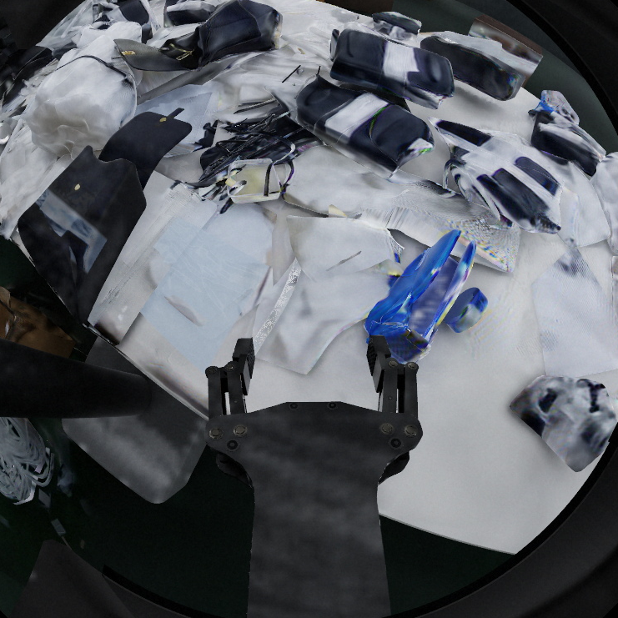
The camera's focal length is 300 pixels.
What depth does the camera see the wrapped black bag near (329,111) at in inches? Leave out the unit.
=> 18.8
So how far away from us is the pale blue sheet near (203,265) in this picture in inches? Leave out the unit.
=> 17.3
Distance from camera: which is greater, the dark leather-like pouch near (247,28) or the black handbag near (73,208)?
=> dark leather-like pouch
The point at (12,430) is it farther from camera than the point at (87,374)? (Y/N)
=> Y.
